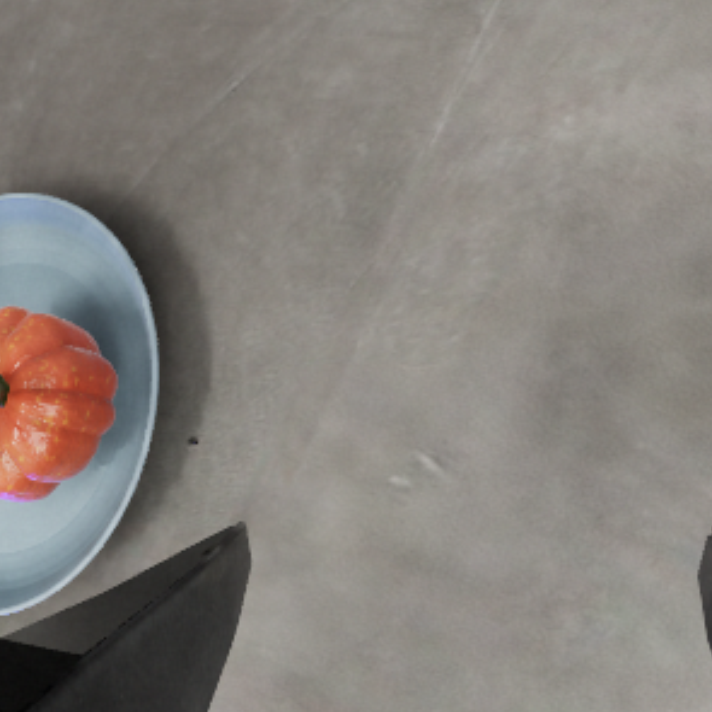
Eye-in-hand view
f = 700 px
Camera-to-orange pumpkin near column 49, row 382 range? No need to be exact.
25 cm
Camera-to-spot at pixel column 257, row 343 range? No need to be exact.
30 cm
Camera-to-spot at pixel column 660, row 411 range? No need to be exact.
27 cm
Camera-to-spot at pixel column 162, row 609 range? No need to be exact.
10 cm
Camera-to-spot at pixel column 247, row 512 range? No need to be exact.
29 cm
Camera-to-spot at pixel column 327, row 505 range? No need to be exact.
29 cm
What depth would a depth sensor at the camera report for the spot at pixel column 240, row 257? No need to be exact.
31 cm
